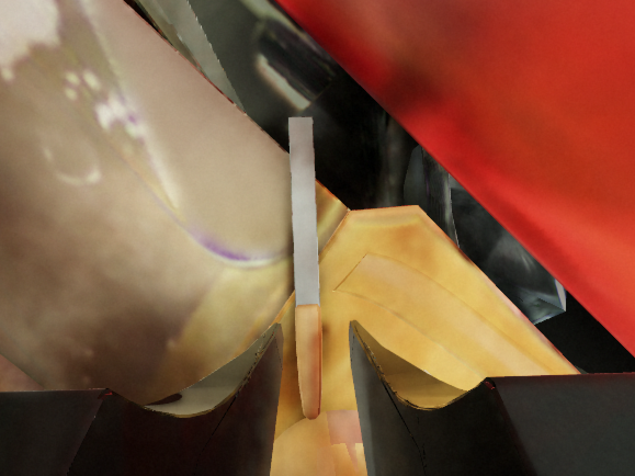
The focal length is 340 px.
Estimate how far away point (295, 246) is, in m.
0.16
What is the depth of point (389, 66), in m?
0.13
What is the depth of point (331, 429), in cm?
16.1
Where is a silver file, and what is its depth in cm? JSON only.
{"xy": [313, 312], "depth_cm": 15.8}
